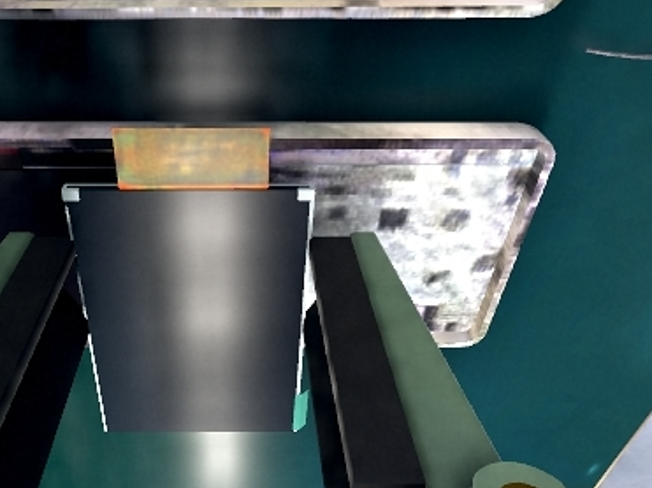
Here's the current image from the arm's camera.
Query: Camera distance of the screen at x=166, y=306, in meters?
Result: 0.105
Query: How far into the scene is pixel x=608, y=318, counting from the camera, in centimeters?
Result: 16.2
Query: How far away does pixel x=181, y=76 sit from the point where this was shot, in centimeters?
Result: 10.4
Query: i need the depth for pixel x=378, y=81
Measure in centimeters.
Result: 11.1
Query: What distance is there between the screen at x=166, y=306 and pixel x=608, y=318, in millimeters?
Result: 118
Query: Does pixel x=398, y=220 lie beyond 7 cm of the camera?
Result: Yes
